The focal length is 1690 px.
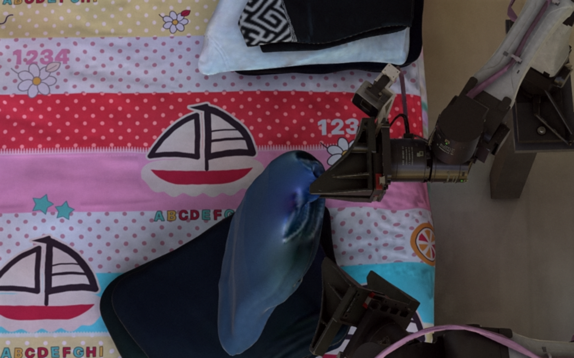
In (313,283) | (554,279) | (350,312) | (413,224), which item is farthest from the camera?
(554,279)

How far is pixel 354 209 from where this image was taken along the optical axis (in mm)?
2642

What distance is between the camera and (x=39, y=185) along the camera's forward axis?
2.671 m

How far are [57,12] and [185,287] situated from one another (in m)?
0.557

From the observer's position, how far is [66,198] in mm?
2665

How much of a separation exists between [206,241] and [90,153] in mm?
291

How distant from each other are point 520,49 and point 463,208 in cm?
98.3

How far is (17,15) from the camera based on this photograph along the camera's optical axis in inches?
108.66

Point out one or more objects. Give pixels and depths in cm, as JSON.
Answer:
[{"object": "folded blue jeans", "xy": [275, 206], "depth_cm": 219.6}]

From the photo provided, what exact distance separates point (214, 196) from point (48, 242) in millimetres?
269

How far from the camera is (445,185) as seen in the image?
319.6 centimetres

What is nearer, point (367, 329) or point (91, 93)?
point (367, 329)

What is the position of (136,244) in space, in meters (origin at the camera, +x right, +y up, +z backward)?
(-0.236, -0.102, -2.648)

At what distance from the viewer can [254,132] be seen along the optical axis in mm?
2696

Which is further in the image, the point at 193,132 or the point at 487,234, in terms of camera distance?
the point at 487,234

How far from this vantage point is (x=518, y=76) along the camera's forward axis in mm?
2225

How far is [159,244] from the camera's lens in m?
2.648

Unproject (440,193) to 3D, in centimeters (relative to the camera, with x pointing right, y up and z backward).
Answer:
(28.9, -2.8, -319.0)
